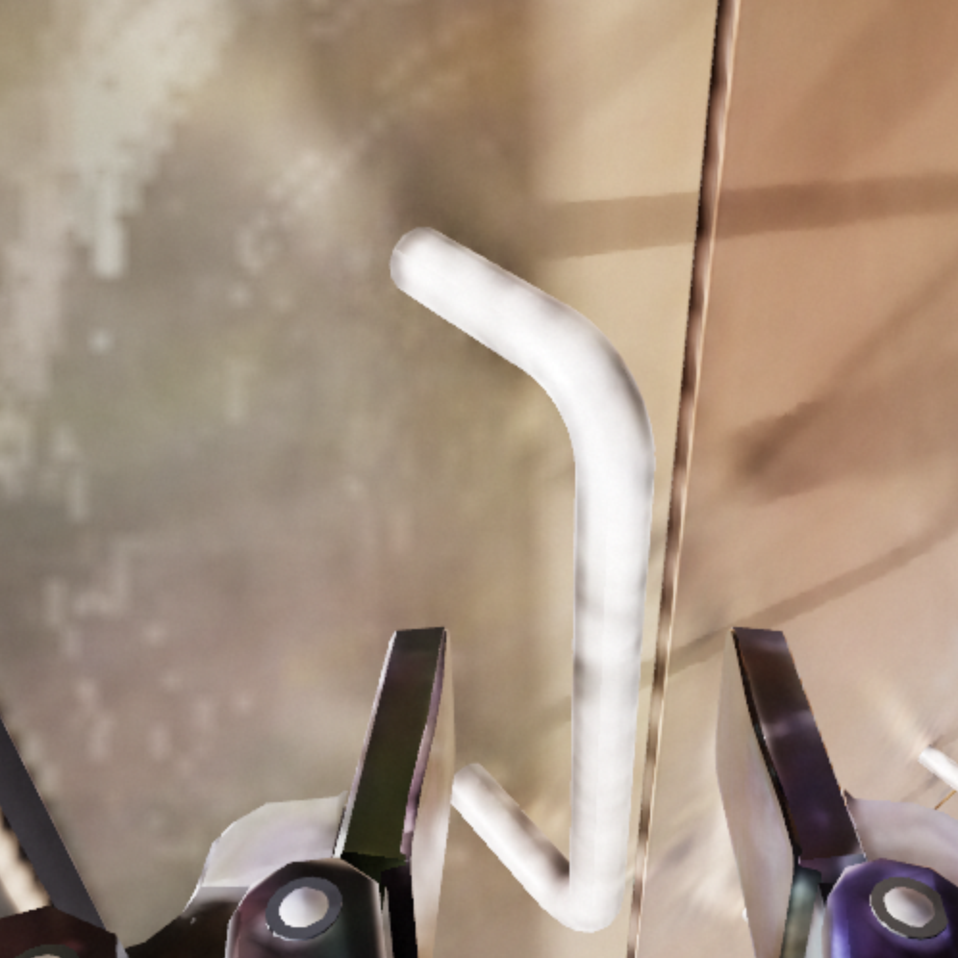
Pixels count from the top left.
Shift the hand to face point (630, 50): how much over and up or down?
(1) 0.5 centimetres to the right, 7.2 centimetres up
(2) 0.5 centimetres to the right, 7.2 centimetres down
(1)
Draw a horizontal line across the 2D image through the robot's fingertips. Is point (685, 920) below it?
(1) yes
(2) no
(1)
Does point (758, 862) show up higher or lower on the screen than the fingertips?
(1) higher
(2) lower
(2)
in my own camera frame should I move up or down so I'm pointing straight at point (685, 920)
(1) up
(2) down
(2)
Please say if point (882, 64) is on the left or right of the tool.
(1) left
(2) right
(2)
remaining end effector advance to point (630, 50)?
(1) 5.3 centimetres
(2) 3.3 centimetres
(2)
